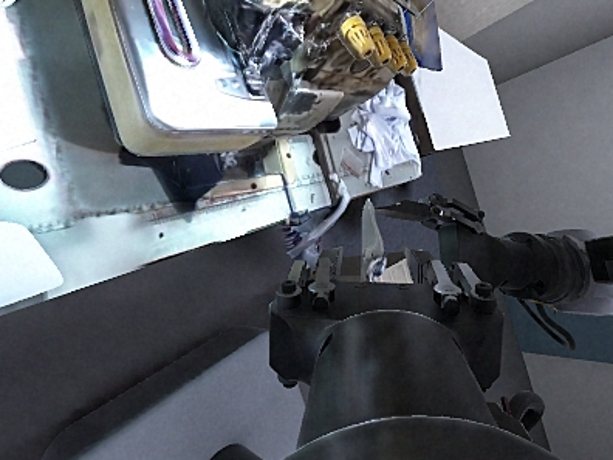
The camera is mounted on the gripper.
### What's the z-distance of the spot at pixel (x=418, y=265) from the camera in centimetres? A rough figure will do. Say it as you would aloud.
Seventeen centimetres.

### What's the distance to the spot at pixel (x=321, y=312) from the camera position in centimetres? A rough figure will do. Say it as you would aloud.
Twelve centimetres.

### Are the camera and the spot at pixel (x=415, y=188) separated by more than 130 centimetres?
Yes.

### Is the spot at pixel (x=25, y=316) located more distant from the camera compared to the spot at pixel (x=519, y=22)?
No.

